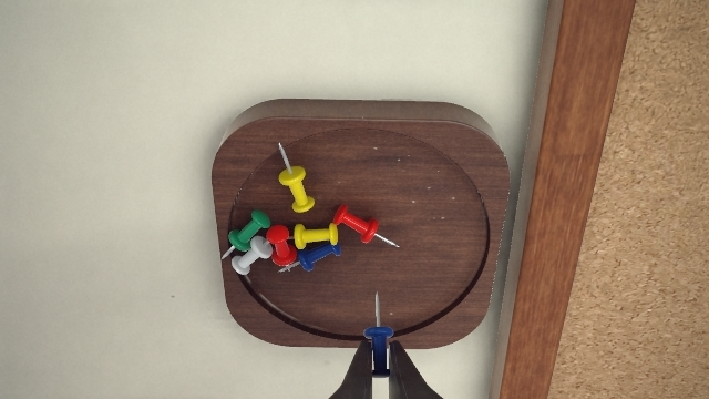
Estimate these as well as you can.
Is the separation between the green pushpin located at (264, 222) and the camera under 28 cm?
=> Yes.
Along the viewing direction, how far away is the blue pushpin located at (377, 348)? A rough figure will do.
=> 17 cm.
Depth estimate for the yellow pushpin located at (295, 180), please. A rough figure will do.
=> 18 cm.
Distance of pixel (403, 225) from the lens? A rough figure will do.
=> 20 cm.
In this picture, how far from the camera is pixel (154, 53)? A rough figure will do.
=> 18 cm.
